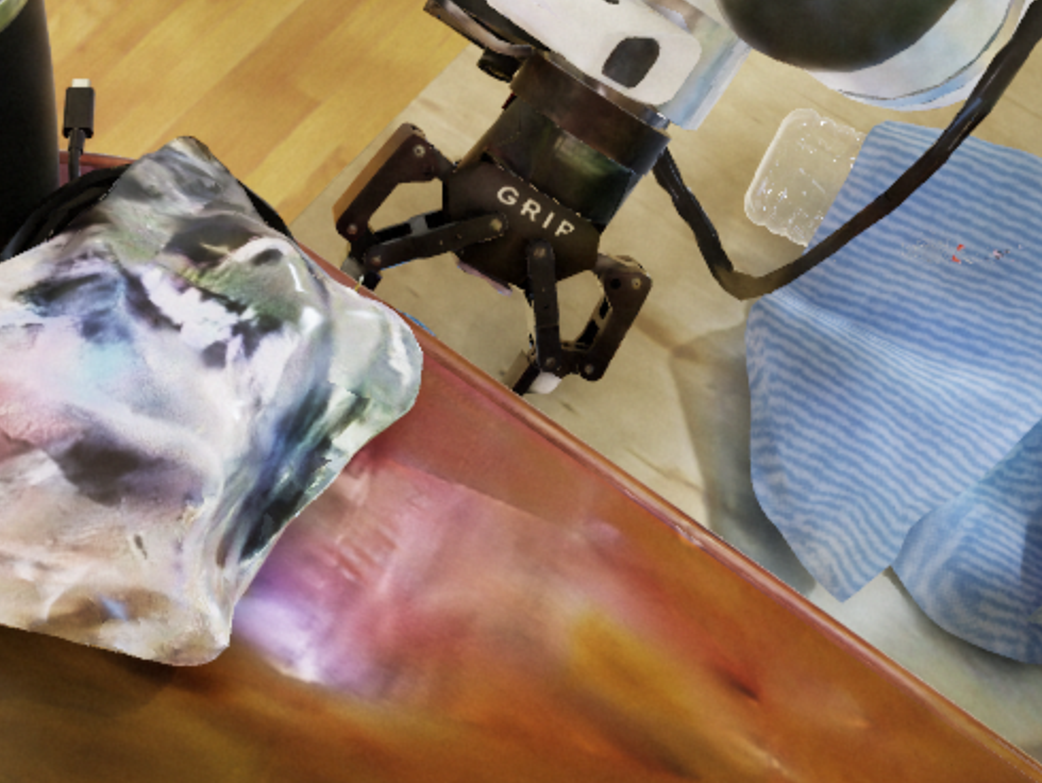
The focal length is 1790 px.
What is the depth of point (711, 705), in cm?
67.3
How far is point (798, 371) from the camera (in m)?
0.86
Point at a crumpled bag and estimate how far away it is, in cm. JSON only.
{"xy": [73, 415], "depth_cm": 65.1}
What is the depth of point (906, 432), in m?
0.84
